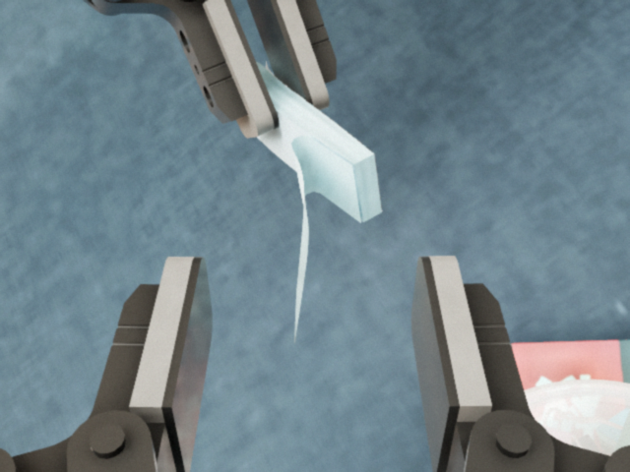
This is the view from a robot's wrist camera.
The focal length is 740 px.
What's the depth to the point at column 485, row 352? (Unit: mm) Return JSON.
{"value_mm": 127}
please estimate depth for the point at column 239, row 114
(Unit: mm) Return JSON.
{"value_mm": 202}
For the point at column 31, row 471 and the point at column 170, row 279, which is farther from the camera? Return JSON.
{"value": "point at column 170, row 279"}
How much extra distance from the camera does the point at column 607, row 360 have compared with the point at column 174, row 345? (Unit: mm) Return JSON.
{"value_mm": 146}
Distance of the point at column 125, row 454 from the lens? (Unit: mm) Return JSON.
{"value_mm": 106}
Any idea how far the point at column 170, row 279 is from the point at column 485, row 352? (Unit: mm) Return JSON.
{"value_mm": 58}
